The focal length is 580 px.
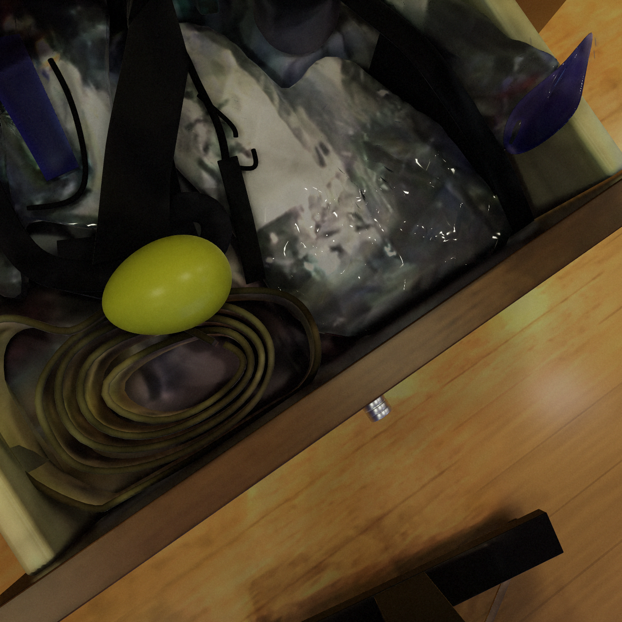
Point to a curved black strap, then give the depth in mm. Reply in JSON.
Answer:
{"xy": [60, 279], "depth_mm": 262}

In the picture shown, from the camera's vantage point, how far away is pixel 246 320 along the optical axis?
27.0cm

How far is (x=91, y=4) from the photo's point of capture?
0.280 meters

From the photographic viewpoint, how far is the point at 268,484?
3.726ft

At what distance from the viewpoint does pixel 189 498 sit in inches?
8.01

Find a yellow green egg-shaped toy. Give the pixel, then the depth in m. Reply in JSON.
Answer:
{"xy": [133, 296], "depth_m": 0.223}

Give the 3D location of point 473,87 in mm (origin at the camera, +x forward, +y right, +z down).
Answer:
(271, 76, -105)

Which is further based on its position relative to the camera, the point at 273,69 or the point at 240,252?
the point at 273,69

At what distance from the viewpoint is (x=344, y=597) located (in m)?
1.126

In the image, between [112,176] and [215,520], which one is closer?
[112,176]

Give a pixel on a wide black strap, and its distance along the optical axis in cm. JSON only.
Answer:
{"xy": [147, 215], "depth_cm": 26.3}

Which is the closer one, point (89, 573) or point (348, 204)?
point (89, 573)

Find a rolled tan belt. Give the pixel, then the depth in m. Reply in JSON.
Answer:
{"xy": [76, 419], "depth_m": 0.251}

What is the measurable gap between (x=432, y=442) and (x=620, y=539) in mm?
435

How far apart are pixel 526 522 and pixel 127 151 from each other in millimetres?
1029

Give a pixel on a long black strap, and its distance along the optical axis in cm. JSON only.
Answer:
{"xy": [436, 78], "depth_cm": 27.0}

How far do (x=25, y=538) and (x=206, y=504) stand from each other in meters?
0.073

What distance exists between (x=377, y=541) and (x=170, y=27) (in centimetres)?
107.5

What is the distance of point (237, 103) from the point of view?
0.296m

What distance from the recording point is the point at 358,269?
0.289 meters

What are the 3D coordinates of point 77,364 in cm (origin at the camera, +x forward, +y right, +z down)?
(25.7, -10.4, 2.4)

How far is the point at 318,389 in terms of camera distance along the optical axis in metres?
0.212
